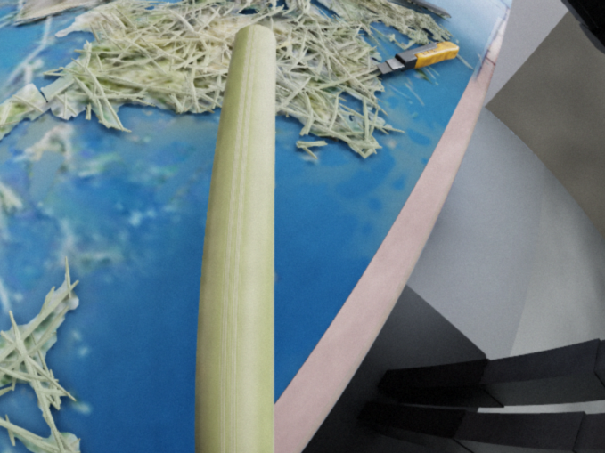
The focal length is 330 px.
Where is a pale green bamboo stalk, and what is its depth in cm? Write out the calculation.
Position in the image: (245, 166)
Opposite edges: (201, 268), (274, 268)
Apparent size = 274 - 201 = 73 px
True size ≈ 2.1 cm
Depth = focal length * true size / apparent size = 330 * 2.1 / 73 = 9.5 cm
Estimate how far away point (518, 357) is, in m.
0.373
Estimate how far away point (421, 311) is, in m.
0.833
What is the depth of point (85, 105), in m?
0.178
